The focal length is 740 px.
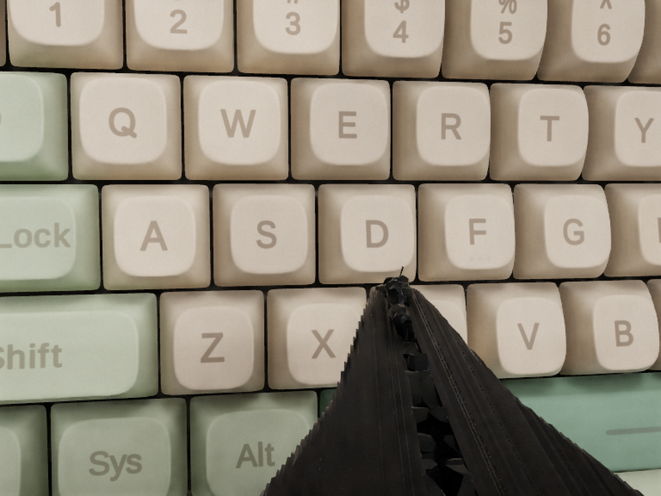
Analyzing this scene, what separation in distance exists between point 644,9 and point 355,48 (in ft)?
0.176

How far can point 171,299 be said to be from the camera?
129 mm

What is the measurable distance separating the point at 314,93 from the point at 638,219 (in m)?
0.065

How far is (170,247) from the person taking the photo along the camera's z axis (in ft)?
0.407

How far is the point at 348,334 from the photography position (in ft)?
0.425

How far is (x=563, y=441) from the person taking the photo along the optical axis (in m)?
0.060

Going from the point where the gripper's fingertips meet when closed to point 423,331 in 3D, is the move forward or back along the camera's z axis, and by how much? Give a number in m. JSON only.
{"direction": "back", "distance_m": 0.021}

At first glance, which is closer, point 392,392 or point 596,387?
point 392,392

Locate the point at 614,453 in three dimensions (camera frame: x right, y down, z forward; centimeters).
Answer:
(5.3, 3.8, 13.9)

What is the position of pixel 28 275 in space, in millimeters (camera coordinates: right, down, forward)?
(-49, 5, 120)

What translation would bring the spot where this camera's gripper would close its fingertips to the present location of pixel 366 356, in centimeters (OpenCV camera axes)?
(-0.5, 0.1, -2.8)

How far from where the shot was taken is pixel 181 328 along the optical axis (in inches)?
4.90

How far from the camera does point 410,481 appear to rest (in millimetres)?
54

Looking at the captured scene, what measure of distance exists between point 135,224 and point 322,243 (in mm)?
33

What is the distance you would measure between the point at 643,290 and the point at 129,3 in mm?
107

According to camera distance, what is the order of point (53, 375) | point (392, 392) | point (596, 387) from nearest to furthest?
point (392, 392) → point (53, 375) → point (596, 387)

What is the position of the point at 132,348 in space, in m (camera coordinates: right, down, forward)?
(-0.033, 0.017, 0.123)

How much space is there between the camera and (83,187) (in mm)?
126

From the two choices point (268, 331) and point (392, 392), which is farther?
point (268, 331)

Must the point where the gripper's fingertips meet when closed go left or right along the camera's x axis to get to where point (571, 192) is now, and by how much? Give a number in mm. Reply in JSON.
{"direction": "right", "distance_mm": 37}

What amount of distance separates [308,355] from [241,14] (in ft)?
0.197

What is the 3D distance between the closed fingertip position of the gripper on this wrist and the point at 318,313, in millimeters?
28

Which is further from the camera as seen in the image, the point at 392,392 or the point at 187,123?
the point at 187,123

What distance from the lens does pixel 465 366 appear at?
0.073 meters

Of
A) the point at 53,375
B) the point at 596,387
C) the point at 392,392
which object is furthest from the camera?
the point at 596,387

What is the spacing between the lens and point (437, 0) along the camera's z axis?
12.8 centimetres

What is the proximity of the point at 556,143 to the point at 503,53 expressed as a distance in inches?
0.75
